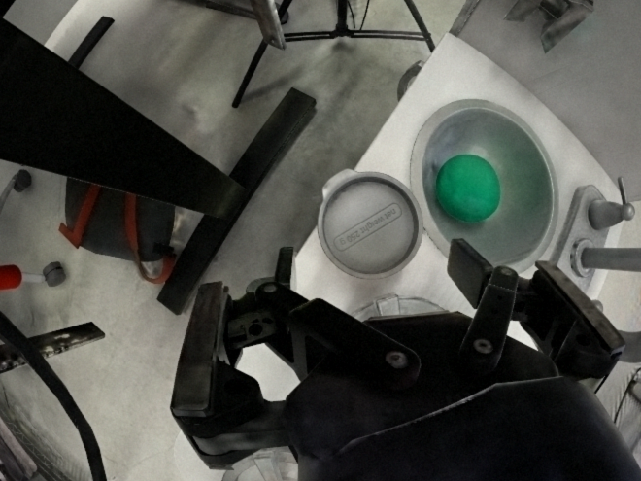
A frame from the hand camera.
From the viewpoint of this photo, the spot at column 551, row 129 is 24.4 centimetres away.
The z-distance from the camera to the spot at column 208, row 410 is 5.9 centimetres.
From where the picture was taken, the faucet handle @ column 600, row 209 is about 20.8 centimetres away.
